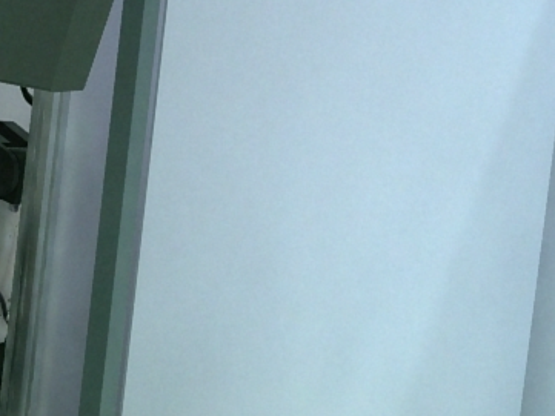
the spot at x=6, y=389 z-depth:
8ft
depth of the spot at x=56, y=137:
8ft
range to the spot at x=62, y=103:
8ft
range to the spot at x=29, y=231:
8ft
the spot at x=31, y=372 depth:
8ft
